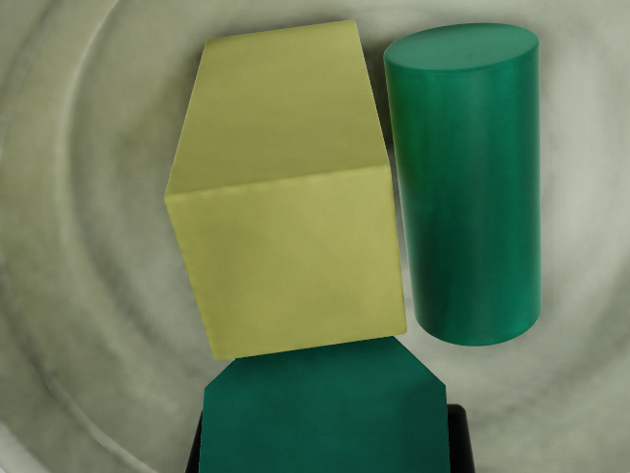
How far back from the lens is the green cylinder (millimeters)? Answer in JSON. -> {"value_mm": 137}
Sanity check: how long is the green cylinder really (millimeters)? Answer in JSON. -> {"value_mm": 64}
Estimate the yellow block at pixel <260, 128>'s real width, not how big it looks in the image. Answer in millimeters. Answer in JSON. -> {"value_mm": 29}
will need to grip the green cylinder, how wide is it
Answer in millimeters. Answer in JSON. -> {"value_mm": 27}
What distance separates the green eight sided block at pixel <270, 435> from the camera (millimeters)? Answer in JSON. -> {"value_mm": 109}
